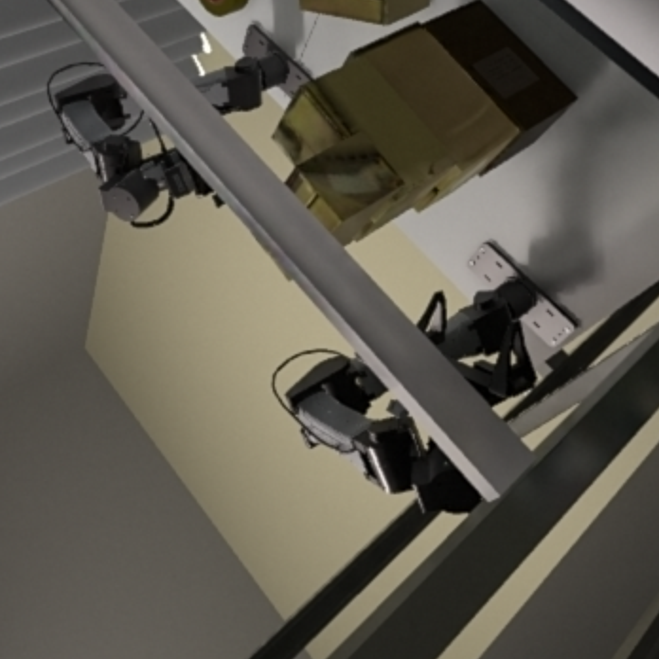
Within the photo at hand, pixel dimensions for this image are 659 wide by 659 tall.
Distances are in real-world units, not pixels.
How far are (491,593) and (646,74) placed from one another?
74.4 centimetres

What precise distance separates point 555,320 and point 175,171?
0.673m

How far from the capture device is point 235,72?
1.320m

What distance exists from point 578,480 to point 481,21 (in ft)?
2.210

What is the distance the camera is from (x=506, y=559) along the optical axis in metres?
0.609

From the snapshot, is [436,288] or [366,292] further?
[436,288]

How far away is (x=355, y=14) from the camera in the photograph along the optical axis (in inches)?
43.17

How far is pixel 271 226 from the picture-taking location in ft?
2.214

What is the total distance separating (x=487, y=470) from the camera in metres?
0.632

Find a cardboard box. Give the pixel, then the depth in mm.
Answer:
(423, 78), 955 mm

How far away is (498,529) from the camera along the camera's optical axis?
0.615 m

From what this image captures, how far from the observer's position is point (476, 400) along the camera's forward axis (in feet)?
2.171

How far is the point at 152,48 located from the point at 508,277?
2.494ft

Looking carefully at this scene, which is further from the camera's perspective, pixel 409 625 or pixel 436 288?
pixel 436 288

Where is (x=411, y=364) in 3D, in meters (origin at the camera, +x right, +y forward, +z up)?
(0.068, 0.656, -0.028)

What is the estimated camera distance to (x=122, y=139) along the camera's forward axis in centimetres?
109.6

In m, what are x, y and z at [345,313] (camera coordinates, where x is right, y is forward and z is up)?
(0.013, 0.657, 0.015)
